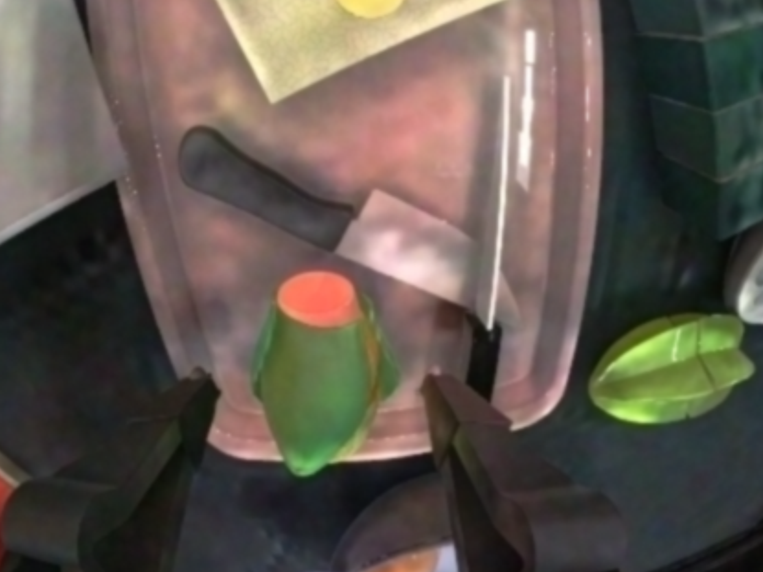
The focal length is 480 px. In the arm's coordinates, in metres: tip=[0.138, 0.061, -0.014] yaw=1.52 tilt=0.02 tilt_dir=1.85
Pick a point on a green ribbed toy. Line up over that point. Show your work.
Green ribbed toy: pixel (710, 333)
Going straight down, the gripper lands at: (318, 336)
Error right in the image ≈ 0.159 m
Error up in the image ≈ 0.000 m
Image right, in the arm's axes = (cos(yaw), sin(yaw)) = (cos(1.52), sin(1.52)) = (0.051, 0.999)
Image up, in the arm's axes = (-sin(yaw), cos(yaw)) = (-0.999, 0.051)
Move = error right × image right + error up × image up = 0.159 × (0.051, 0.999) + 0.000 × (-0.999, 0.051) = (0.008, 0.159) m
Target = tip + move = (0.138, 0.061) + (0.008, 0.159) = (0.146, 0.220) m
Distance to move = √(0.008² + 0.159²) = 0.159 m
Lined up already (within 0.02 m)? 0.159 ≥ 0.02, so no
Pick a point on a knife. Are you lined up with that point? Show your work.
Knife: pixel (412, 258)
Going straight down, the gripper lands at: (318, 336)
Error right in the image ≈ 0.030 m
Error up in the image ≈ 0.032 m
Image right, in the arm's axes = (cos(yaw), sin(yaw)) = (cos(1.52), sin(1.52)) = (0.051, 0.999)
Image up, in the arm's axes = (-sin(yaw), cos(yaw)) = (-0.999, 0.051)
Move = error right × image right + error up × image up = 0.030 × (0.051, 0.999) + 0.032 × (-0.999, 0.051) = (-0.030, 0.032) m
Target = tip + move = (0.138, 0.061) + (-0.030, 0.032) = (0.108, 0.093) m
Distance to move = √((-0.030)² + 0.032²) = 0.044 m
Lined up (within 0.02 m)? 0.044 ≥ 0.02, so no
